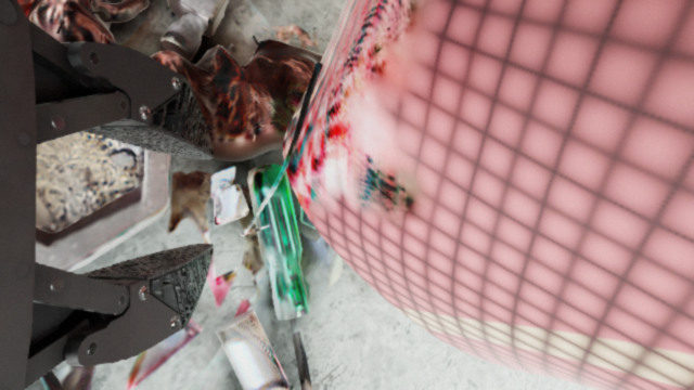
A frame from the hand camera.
gripper advance to level with the small off-white scrap at 231,203 (metres) = 0.033
forward gripper travel left to the green screwdriver at 273,245 (metres) = 0.035
sideways offset of the spot at pixel 373,330 from fingertips (metres) = right 0.089
offset to the spot at pixel 172,41, gripper frame (metres) = left 0.037, up 0.101 and forward 0.030
side offset from the jaws to the green screwdriver at 273,245 (metres) = right 0.027
the small off-white scrap at 231,203 alignment move from the gripper axis (metres) = right 0.000 and down 0.001
left or right from the jaws to the spot at pixel 170,232 = left
